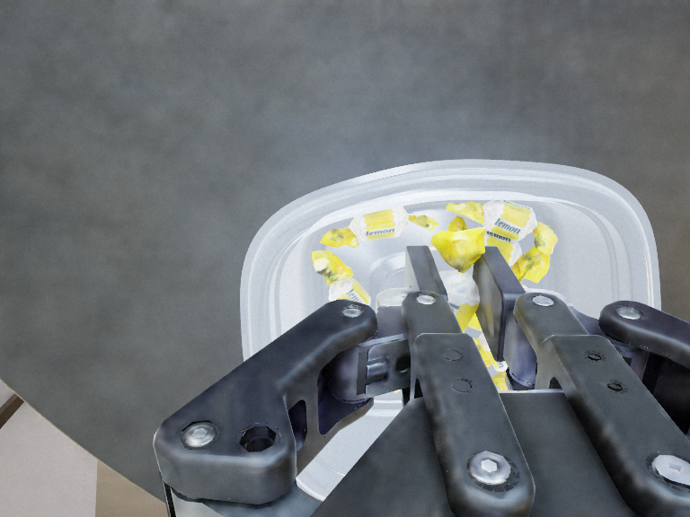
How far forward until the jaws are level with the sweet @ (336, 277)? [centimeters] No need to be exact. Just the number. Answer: 7
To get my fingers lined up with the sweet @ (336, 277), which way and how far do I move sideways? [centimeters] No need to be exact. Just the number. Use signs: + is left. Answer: 4
